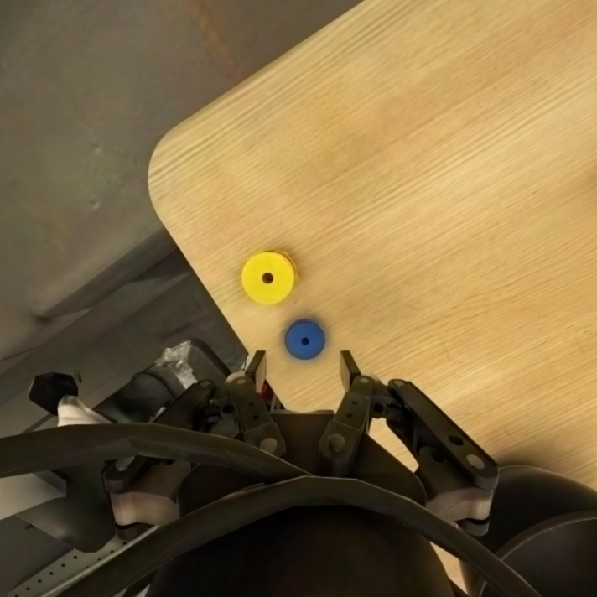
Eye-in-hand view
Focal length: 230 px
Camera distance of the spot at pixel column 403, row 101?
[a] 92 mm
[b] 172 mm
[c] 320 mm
[b] 172 mm
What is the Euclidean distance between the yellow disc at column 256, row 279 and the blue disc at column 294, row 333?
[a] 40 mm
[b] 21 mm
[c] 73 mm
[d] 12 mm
[c] 73 mm
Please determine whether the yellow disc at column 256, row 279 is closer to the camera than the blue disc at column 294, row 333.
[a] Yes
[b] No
[a] Yes
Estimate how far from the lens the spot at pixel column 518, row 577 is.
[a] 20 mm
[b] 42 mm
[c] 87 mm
[b] 42 mm
